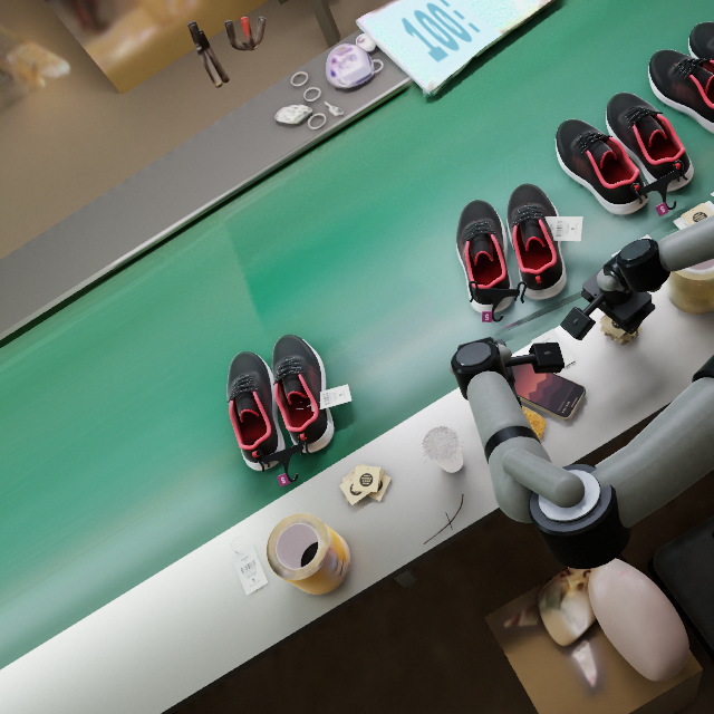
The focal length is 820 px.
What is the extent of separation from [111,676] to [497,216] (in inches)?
45.58

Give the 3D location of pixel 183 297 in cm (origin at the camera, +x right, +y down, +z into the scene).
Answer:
(-40.5, -13.9, 190.1)

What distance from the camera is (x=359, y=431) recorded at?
5.222 feet

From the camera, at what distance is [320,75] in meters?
2.067

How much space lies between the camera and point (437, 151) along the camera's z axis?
1857mm

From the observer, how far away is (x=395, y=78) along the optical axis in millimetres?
1975

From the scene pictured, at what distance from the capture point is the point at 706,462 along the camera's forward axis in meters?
0.794

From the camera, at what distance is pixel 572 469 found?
0.828m

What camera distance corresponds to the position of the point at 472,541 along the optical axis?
214.5 cm

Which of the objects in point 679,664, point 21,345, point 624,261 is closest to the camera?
point 624,261

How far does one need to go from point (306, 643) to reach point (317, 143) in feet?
4.234

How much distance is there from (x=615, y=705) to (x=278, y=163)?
1365 millimetres

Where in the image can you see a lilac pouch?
(346, 70)

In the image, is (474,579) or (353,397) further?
(474,579)

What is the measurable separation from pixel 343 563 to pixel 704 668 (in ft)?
3.204

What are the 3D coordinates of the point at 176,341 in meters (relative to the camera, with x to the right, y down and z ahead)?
(-0.408, -0.034, 1.845)

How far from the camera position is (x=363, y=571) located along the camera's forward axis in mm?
1439

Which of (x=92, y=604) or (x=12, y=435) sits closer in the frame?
(x=92, y=604)
